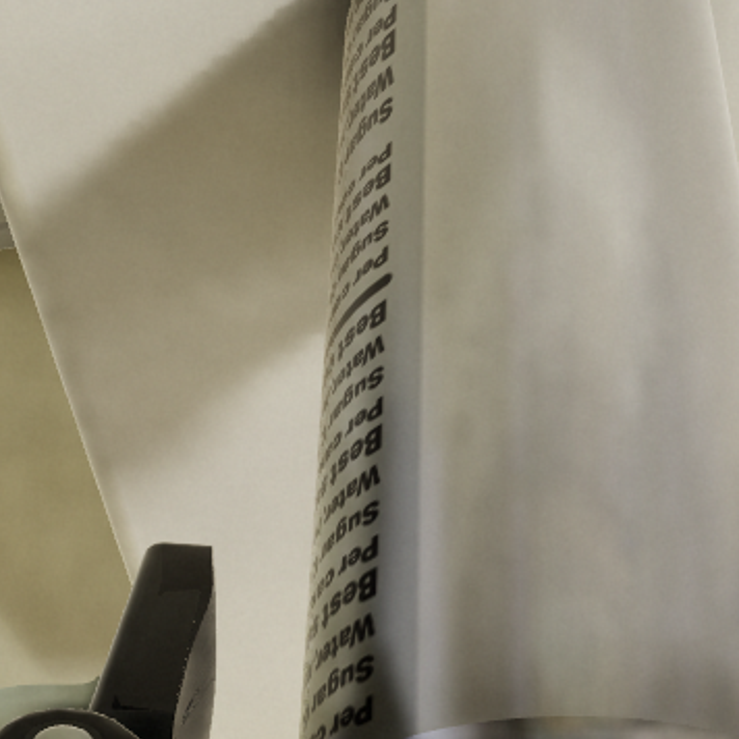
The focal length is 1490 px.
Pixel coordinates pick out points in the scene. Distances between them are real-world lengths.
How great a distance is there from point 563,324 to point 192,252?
13.1 centimetres

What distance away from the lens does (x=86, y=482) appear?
66.5cm

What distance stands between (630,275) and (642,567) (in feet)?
0.128

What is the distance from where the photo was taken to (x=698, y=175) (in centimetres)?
18.7

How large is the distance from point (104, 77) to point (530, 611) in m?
0.143

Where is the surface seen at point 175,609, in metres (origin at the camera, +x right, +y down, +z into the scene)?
(-0.018, 0.022, 0.135)

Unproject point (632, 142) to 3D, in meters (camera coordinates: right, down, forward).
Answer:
(0.032, -0.028, 0.184)

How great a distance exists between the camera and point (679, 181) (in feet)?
0.603

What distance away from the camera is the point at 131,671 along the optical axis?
0.124 m

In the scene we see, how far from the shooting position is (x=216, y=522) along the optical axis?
35.1cm

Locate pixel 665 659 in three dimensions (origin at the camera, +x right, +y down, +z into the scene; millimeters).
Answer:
(27, 27, 138)

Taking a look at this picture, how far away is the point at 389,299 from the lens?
0.579 ft

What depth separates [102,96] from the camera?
0.830 feet

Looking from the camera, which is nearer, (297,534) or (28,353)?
(297,534)

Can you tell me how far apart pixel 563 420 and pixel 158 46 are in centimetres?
12.0

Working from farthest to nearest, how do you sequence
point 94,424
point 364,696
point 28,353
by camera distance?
point 28,353
point 94,424
point 364,696

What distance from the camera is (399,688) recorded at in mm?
142

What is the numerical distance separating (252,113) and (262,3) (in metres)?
0.022

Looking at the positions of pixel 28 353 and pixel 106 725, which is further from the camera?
pixel 28 353

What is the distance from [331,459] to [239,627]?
0.227m

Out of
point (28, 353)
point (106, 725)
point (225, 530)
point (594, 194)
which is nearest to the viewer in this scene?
point (106, 725)

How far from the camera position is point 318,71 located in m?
0.249
